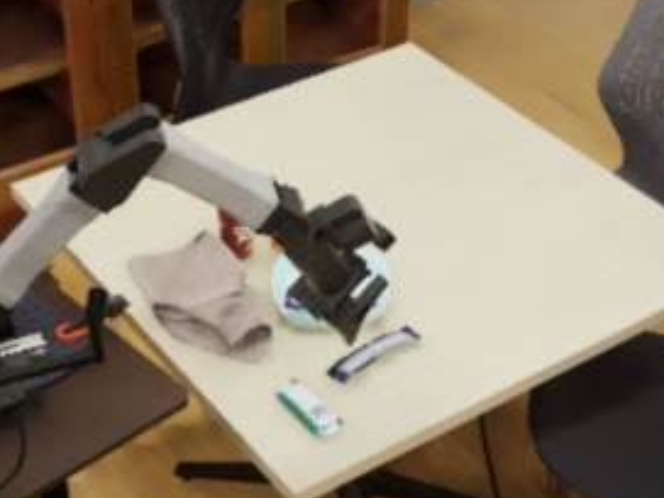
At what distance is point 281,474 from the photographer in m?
1.971

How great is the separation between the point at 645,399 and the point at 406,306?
0.533m

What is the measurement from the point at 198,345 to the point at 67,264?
4.510 ft

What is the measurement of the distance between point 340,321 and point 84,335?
1.236 ft

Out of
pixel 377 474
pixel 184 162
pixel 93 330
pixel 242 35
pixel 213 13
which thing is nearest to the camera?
pixel 93 330

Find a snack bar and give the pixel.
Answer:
(340, 374)

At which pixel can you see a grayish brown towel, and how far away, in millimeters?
(189, 303), 2195 millimeters

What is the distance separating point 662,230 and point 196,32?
1226 millimetres

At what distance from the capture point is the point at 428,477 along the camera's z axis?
2.927 m

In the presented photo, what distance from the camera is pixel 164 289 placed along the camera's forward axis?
2.277 metres

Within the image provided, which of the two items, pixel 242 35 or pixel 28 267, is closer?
pixel 28 267

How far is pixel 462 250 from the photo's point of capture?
2.387m

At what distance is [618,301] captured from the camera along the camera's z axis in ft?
7.495

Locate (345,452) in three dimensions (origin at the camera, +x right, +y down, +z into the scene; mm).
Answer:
(19, 287, 2007)

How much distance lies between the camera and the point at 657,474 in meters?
2.385

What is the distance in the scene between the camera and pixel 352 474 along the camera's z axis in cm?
199.9

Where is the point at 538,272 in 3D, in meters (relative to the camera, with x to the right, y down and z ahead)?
(0.336, 0.038, 2.342)

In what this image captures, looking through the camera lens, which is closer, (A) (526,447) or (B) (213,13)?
(A) (526,447)

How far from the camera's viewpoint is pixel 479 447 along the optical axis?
2.994m
